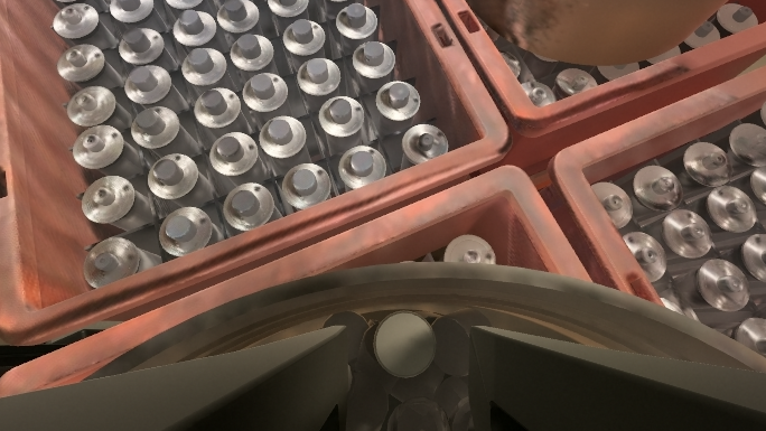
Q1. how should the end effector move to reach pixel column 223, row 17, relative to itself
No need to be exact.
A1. 0.13 m to the left / 0.14 m up / 0.26 m forward

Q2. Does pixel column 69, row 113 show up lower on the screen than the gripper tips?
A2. no

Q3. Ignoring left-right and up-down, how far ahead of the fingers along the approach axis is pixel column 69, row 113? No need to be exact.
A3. 0.22 m

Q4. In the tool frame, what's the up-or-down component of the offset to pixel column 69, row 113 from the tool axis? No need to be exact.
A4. 0.06 m up

